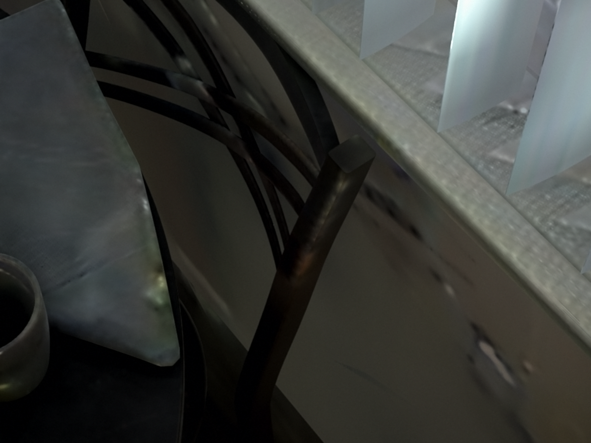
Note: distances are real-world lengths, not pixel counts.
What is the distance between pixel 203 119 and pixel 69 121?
6.76 inches

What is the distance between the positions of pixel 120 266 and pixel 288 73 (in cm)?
22.0

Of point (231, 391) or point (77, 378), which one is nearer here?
point (77, 378)

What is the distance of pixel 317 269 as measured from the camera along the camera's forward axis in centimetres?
99.9

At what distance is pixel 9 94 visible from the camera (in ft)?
3.42

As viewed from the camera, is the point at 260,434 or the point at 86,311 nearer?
the point at 86,311

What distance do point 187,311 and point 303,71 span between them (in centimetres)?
43.3

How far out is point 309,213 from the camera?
3.030 feet

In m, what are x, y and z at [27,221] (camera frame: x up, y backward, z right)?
(0.000, -0.974, -0.235)

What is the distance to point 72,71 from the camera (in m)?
1.06

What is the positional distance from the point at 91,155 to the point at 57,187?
0.04m

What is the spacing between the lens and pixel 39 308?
82.7 centimetres

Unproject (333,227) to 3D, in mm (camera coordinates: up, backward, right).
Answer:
(-5, -935, 32)

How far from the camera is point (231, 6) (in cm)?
103.3

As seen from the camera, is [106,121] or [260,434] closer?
[106,121]

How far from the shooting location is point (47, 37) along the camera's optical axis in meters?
1.08

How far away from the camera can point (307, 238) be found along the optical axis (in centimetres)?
94.4
